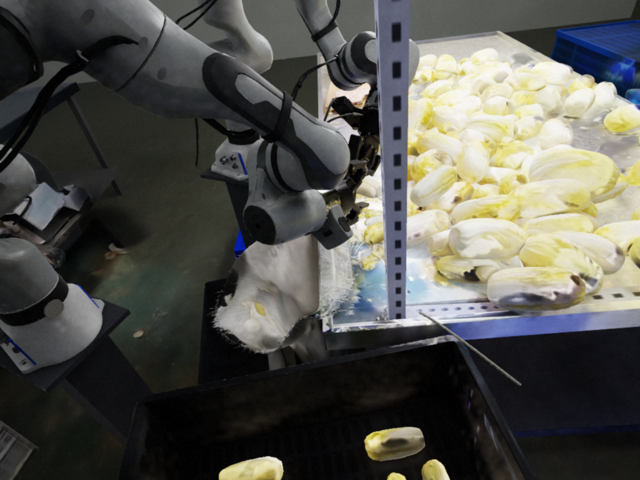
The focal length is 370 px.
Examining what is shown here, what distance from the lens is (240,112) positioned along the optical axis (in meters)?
0.457

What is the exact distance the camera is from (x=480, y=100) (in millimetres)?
1369

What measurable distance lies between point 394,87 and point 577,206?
0.610 meters

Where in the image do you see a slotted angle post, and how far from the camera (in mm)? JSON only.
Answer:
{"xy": [390, 19], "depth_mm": 382}

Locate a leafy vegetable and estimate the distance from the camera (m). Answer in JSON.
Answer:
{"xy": [537, 201], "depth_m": 0.817}

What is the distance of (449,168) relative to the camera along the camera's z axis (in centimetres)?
91.9

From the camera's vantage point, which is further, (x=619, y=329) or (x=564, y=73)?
(x=564, y=73)

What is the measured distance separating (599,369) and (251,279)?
114.9 centimetres

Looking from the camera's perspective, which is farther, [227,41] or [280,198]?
[227,41]

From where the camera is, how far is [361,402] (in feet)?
2.533

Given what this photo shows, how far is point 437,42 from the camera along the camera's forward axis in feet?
7.478

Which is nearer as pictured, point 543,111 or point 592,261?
point 592,261

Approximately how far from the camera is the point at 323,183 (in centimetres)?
55.2

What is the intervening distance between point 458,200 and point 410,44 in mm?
384

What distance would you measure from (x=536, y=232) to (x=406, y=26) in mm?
609

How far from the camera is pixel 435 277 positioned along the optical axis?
0.810m

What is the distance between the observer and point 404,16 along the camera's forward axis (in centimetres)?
38.0

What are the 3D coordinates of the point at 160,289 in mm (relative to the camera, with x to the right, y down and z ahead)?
(-874, 272, 2040)

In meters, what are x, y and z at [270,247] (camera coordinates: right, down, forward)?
(-0.153, 0.024, 1.148)
